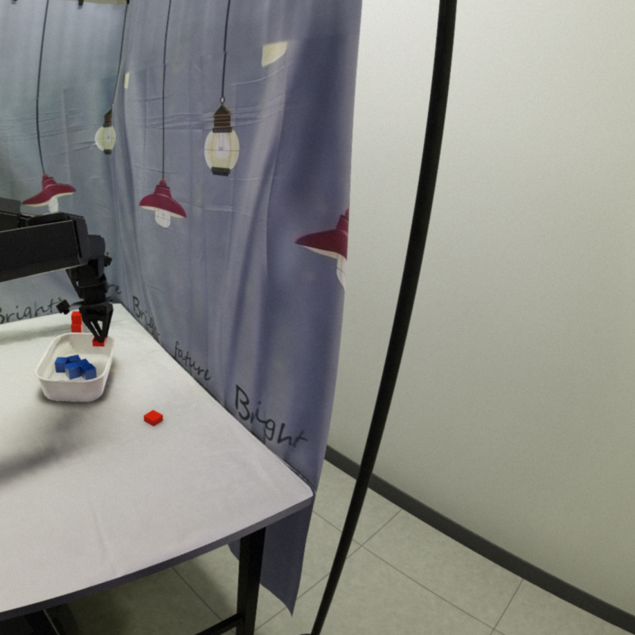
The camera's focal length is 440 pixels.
The estimated depth of the surface at (325, 575) from the camera is 1.39 metres.
The camera sees the surface at (370, 590) at a depth of 1.34 metres.
The distance from the surface at (466, 418) to the surface at (449, 302) is 0.42 metres.
Straight-line distance, the surface at (487, 401) to the surface at (504, 84): 1.02 metres.
The distance between the lens and the surface at (118, 595) is 1.15 metres.
